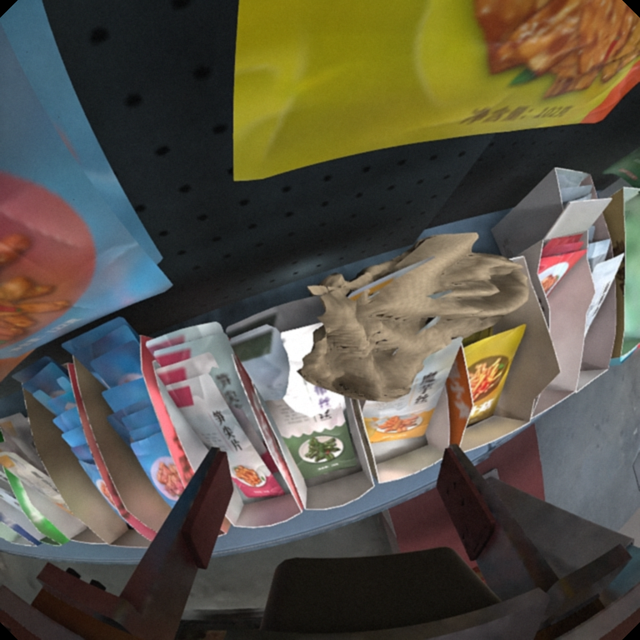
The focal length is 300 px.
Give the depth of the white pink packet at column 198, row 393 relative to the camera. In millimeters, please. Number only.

216

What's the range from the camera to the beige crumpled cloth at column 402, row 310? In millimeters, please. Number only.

172

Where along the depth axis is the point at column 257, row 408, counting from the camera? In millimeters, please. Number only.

225

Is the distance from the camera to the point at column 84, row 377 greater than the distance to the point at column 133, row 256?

Yes.

